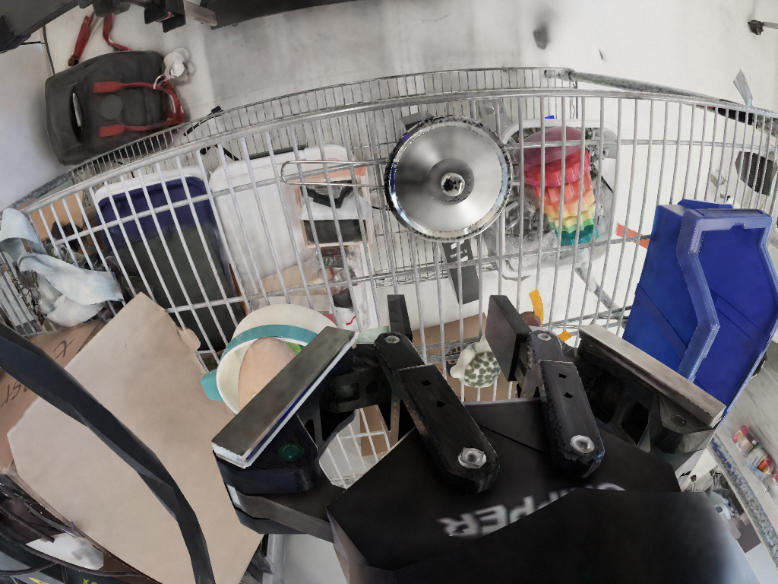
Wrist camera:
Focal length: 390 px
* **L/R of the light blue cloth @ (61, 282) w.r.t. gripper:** left
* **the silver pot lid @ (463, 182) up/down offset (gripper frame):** up: 4.5 cm
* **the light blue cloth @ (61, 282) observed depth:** 29.0 cm
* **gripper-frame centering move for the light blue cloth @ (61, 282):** left: 34.9 cm and down: 2.8 cm
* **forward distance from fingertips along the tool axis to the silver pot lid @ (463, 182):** 11.6 cm
